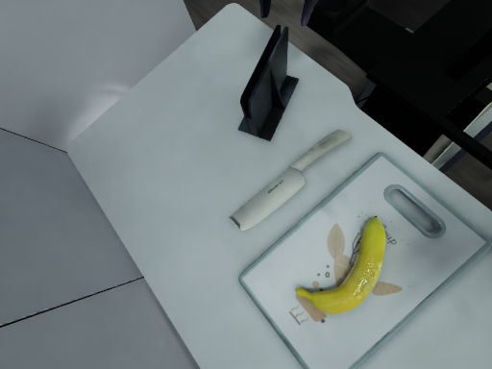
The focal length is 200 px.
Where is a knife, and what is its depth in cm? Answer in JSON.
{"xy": [272, 193], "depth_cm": 40.4}
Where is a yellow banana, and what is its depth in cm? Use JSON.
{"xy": [329, 300], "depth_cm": 31.7}
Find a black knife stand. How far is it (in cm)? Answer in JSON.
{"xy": [263, 103], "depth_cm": 38.5}
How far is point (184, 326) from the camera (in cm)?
38.5
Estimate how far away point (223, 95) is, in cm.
47.8
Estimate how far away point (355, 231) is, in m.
0.36
